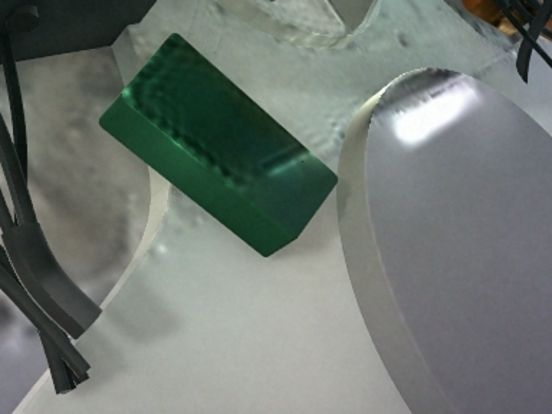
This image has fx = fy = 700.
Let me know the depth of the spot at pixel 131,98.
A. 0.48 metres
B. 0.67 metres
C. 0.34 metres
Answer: C
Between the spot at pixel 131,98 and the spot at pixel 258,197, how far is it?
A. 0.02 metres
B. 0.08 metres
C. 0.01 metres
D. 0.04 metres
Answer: B
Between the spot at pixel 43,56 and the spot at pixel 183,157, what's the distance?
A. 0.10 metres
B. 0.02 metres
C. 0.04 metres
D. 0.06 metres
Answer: A
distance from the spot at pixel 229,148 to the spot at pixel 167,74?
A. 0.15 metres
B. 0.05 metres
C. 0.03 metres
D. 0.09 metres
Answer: B
